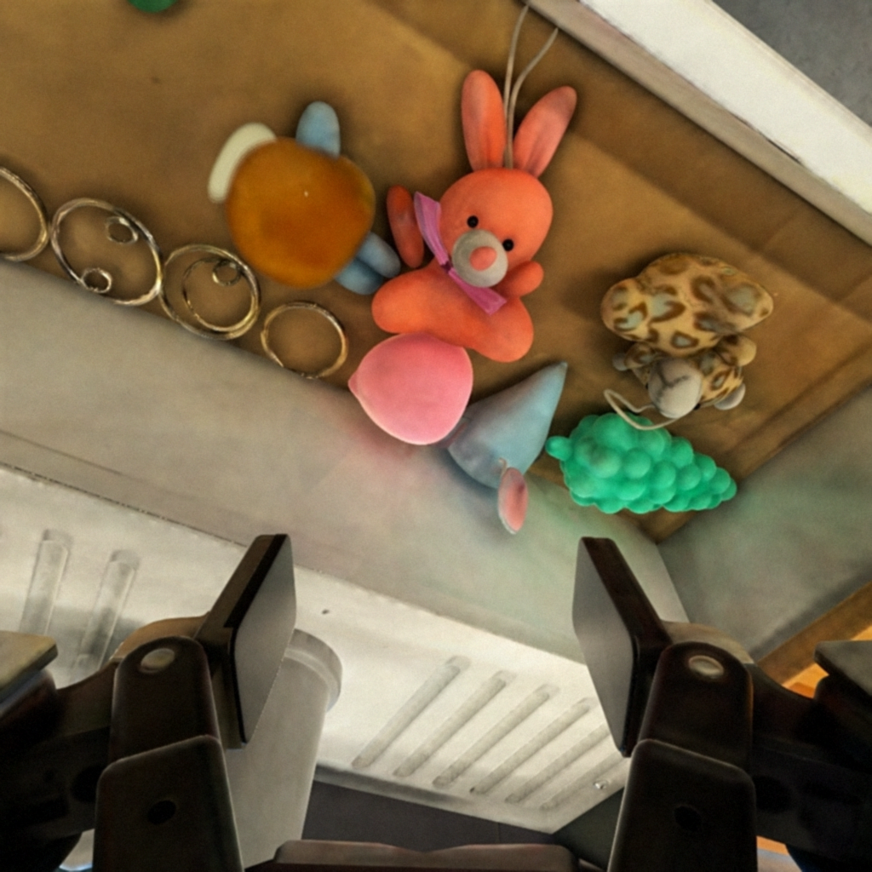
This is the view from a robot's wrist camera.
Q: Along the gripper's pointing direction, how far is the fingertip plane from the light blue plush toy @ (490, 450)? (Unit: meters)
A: 0.109 meters
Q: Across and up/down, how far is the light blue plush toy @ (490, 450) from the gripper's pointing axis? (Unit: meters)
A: 0.022 meters to the right, 0.013 meters down
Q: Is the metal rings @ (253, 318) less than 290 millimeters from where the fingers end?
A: Yes
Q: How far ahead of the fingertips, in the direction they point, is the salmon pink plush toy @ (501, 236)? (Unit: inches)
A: 2.7 inches
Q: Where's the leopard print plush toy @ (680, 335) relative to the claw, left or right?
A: Right
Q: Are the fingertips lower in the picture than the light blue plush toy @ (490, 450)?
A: Yes
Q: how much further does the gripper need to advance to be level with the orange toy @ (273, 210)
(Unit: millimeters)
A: 70 millimeters
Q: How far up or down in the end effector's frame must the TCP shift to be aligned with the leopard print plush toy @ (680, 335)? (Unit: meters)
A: 0.037 meters up
